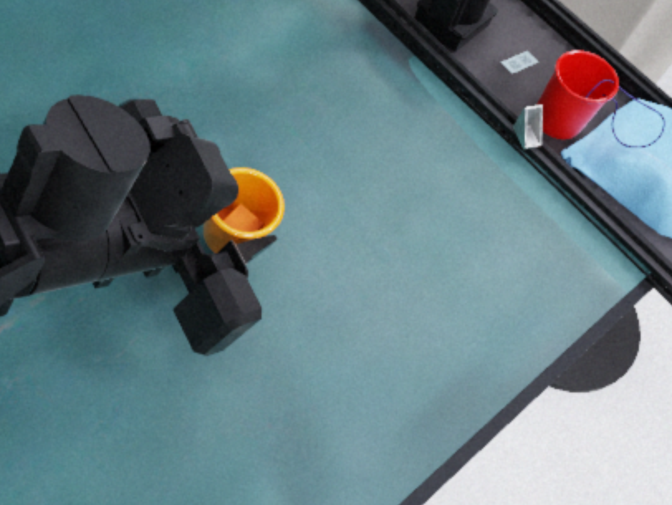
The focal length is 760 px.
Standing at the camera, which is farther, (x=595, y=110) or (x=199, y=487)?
(x=595, y=110)

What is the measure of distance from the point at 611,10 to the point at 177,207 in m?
0.881

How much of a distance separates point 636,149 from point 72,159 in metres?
0.567

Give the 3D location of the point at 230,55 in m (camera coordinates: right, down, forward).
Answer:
(-0.105, -0.196, 0.751)

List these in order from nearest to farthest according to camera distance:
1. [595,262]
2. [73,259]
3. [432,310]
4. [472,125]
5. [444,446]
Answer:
[73,259] < [444,446] < [432,310] < [595,262] < [472,125]

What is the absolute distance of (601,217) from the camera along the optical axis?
0.709m

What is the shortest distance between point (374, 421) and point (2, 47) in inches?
19.25

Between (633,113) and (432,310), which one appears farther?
(633,113)

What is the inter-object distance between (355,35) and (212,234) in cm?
31.7

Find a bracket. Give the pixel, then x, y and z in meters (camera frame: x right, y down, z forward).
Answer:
(528, 123), at (0.187, -0.125, 0.738)

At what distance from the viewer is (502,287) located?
67.9 cm

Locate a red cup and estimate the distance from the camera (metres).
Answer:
[561, 108], 0.733 metres

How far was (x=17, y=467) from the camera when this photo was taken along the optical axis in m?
0.542

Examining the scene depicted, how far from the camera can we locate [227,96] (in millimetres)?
726

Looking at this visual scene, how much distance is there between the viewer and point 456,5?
2.466 ft

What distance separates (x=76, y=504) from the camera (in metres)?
0.538

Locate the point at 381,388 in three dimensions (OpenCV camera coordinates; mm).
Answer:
(37, 109, 616)

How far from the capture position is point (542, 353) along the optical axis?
0.655 meters

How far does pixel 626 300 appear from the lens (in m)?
0.695
